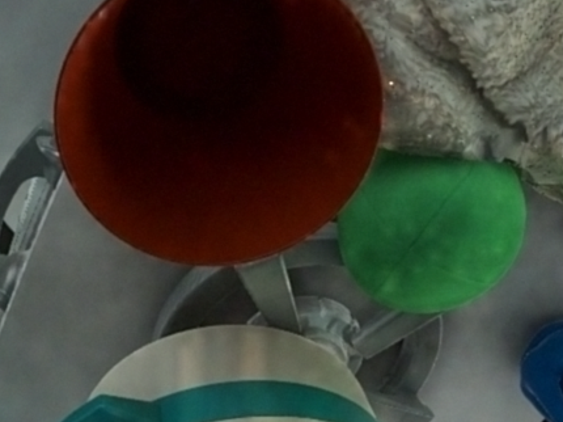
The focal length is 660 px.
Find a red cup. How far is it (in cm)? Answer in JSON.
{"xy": [181, 57], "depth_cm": 21.8}
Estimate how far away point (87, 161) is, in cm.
15.4
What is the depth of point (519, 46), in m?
0.199
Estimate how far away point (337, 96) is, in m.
0.177
